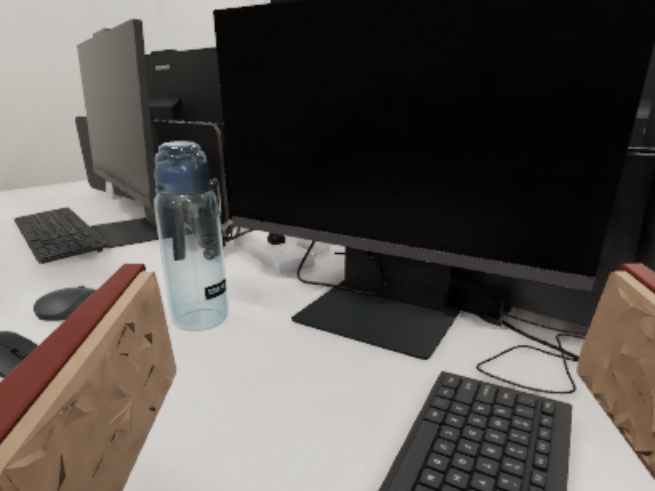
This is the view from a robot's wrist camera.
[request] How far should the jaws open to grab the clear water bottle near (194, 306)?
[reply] 82 mm
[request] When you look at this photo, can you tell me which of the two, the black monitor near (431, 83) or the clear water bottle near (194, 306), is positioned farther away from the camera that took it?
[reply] the clear water bottle
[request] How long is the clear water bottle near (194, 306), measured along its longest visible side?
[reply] 262 mm
